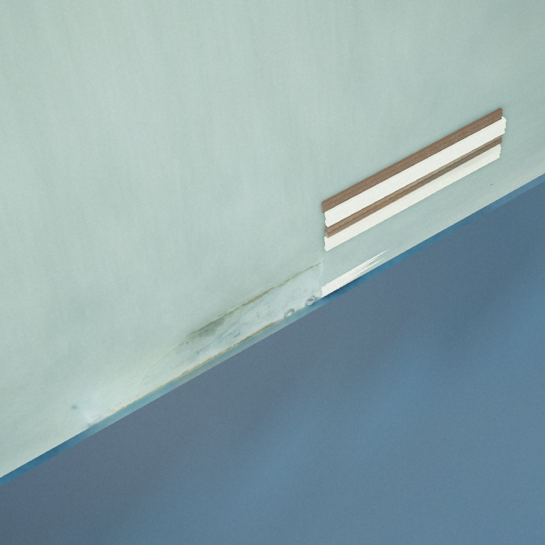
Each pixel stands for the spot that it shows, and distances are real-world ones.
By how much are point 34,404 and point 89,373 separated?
0.486ft

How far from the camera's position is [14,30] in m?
2.74

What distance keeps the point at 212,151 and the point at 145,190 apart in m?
0.17

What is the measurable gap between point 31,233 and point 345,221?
903 mm

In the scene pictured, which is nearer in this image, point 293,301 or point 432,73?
point 432,73

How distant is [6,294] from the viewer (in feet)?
10.44

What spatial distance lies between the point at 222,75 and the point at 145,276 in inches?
21.16

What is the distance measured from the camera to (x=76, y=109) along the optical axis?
295.6cm

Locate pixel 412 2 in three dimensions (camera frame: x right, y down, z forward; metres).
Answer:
(0.313, -0.603, 3.329)

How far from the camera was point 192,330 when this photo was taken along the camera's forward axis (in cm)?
364.0

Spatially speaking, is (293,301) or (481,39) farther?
(293,301)

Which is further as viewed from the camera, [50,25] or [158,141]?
[158,141]

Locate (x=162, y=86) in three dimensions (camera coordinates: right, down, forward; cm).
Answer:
(-22.6, -38.1, 305.0)

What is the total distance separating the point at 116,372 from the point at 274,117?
0.75 metres

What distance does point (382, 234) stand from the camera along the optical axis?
12.606 feet

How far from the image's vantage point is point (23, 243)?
311.3cm

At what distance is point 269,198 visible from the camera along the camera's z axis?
3.48m

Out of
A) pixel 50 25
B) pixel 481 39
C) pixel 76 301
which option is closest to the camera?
pixel 50 25

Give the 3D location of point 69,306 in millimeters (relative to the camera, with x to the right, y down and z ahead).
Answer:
(-452, 75, 3323)

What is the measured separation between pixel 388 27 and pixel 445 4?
0.16 metres

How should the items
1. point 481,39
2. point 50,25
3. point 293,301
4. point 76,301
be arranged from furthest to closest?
point 293,301
point 481,39
point 76,301
point 50,25

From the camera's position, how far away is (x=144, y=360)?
360.6 cm

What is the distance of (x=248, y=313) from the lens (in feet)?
12.23
